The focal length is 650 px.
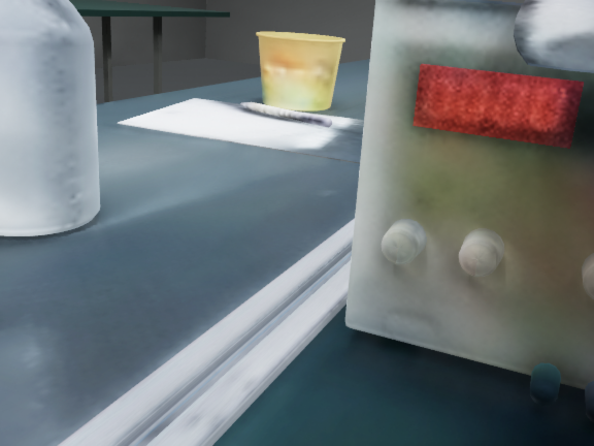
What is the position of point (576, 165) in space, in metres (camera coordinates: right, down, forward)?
(0.098, -0.020, 0.224)

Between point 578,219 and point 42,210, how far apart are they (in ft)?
0.901

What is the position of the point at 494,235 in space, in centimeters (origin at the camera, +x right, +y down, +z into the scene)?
(7.4, 0.5, 24.0)

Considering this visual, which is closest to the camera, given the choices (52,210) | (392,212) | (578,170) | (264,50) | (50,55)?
(578,170)

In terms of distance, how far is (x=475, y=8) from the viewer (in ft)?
0.734

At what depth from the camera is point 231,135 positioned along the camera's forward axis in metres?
0.646

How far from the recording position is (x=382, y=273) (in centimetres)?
26.7

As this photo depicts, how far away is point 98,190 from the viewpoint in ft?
1.305

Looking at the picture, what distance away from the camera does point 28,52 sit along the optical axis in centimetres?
33.3

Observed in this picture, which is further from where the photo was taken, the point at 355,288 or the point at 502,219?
the point at 355,288

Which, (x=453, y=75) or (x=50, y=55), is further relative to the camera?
(x=50, y=55)

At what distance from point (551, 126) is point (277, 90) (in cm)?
61.2

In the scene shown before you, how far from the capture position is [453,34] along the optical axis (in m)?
0.229

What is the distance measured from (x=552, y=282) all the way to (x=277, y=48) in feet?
1.998

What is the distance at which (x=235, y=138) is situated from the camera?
63.4cm

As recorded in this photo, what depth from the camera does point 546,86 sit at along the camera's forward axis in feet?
0.724

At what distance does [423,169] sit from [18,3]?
0.226 meters

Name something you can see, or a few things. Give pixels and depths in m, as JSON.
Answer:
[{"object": "pen", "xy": [327, 122], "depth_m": 0.709}, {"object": "white paper sheet", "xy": [263, 125], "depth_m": 0.707}, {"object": "white plastic bottle", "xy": [27, 155], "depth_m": 0.349}]
